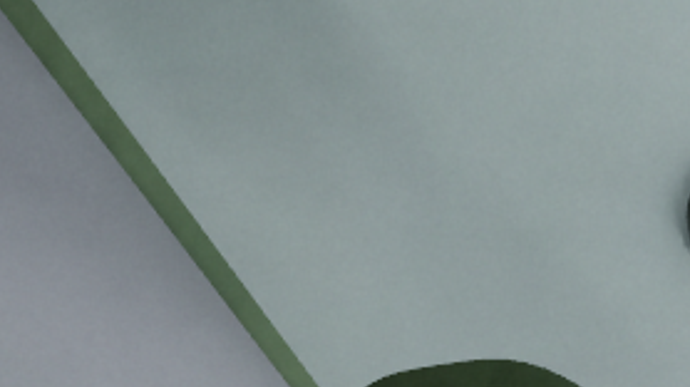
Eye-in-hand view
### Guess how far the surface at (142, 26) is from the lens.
About 18.3 centimeters.

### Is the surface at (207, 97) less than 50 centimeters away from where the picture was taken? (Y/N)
Y.

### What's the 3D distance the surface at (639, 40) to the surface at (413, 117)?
About 3.7 centimeters.

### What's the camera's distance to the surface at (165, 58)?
About 18.6 centimeters.

